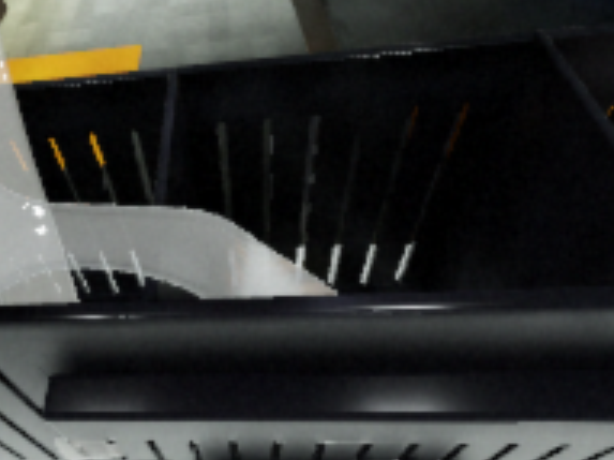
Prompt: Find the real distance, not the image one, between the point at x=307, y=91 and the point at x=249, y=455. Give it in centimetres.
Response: 9.2 cm

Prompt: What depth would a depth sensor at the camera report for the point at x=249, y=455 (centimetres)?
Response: 12.5 cm

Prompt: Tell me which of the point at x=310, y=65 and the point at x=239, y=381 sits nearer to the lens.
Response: the point at x=239, y=381

